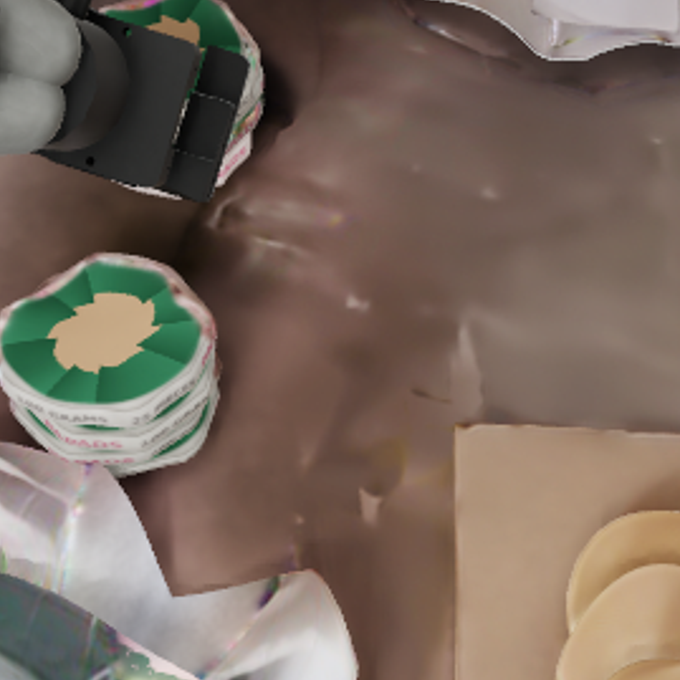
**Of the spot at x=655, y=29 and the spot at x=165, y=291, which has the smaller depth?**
the spot at x=165, y=291

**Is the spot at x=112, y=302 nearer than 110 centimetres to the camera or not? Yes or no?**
yes

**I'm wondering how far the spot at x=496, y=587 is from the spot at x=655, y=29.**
~34.2 centimetres

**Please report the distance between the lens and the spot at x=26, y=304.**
~69.4 centimetres

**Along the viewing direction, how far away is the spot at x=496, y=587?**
~69.8 centimetres

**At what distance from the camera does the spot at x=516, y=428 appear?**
~74.5 centimetres

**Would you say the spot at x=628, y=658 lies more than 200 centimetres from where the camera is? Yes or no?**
no

